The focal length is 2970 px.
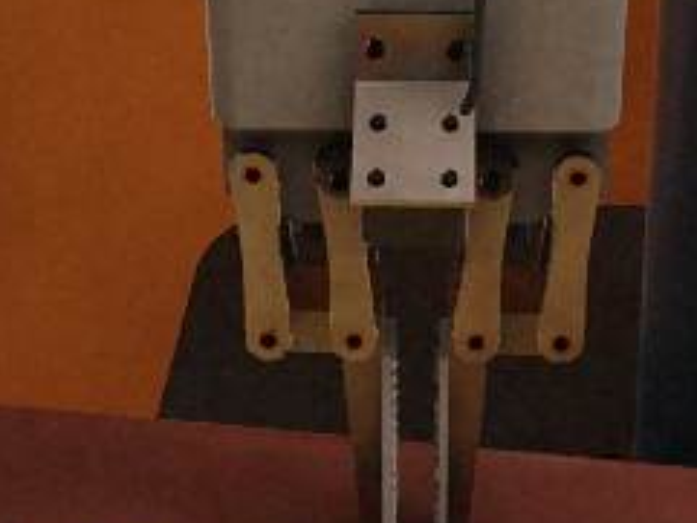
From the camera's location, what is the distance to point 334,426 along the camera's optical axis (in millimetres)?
1177

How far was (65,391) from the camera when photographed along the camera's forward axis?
1.50 m

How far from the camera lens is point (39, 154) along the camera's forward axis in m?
1.44

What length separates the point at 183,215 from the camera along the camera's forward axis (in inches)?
56.78

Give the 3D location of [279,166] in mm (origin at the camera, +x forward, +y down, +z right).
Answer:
(691, -22, -16)

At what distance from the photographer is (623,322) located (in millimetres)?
1254

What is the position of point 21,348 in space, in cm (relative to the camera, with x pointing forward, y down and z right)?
(149.3, 4.3, -16.3)

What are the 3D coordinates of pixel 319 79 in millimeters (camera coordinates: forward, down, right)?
(671, -41, -7)

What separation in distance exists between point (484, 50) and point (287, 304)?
8.2 cm

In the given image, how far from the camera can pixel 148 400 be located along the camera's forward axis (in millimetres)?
1493

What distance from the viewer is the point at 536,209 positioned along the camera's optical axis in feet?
2.28

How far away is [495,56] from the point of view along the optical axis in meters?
0.67

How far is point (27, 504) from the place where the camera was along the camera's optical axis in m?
0.77
